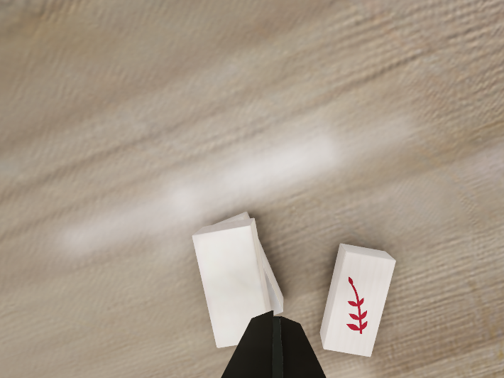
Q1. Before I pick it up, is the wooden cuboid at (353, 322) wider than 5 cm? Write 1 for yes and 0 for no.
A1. 0

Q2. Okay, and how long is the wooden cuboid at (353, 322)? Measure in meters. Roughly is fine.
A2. Looks like 0.06 m.

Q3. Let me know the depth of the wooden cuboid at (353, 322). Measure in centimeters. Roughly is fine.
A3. Looks like 13 cm.

